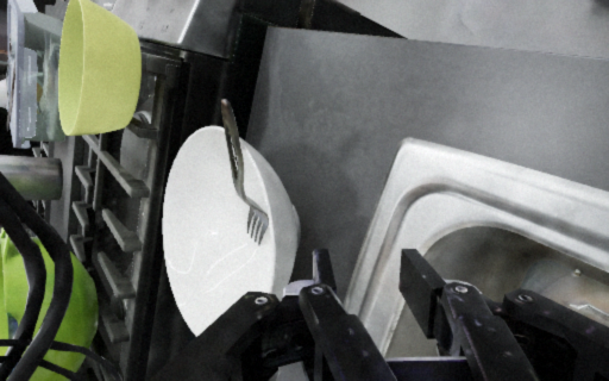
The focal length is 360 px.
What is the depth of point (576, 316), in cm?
10.7
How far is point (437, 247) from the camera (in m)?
0.24
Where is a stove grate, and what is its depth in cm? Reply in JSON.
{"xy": [156, 169], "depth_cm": 34.6}
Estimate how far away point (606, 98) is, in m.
0.17
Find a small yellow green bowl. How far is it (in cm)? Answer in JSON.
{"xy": [102, 94], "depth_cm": 29.2}
